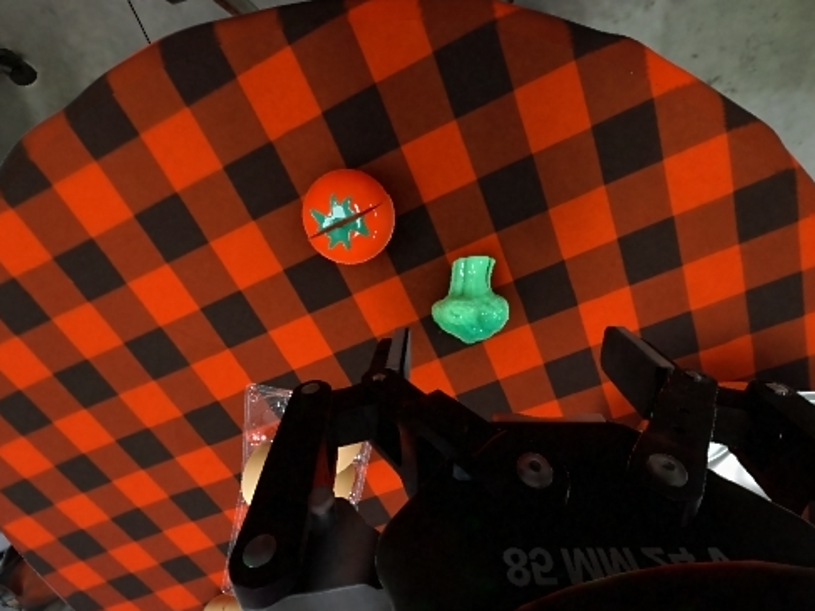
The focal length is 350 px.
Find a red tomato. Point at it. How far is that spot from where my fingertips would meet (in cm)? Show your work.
Where the fingertips would meet: pixel (501, 335), depth: about 16.9 cm
Red tomato: pixel (340, 198), depth: about 20.4 cm
Ahead = object depth - fingertip depth = 20.4 - 16.9 = 3.5 cm
Right of the fingertips: about -8.6 cm
Down from the fingertips: about -7.7 cm
Distance = sqrt(ahead^2 + right^2 + down^2) = sqrt(3.5^2 + (-8.6)^2 + (-7.7)^2) = 12.1 cm
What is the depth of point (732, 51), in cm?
82.5
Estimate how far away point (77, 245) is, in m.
0.264
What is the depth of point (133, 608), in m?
0.430
